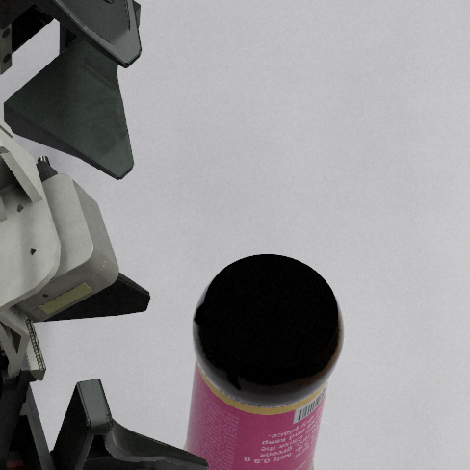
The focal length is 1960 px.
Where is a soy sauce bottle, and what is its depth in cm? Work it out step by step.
Location: (296, 338)
Opposite edges: (195, 358), (334, 369)
Size in the image = sqrt((334 - 195)^2 + (369 - 358)^2) = 139 px
Real size: about 6.0 cm
Depth = focal length * real size / size in the image = 1960 * 6.0 / 139 = 84.6 cm
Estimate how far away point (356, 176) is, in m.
1.17
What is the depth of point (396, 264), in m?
1.14
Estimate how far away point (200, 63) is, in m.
1.22
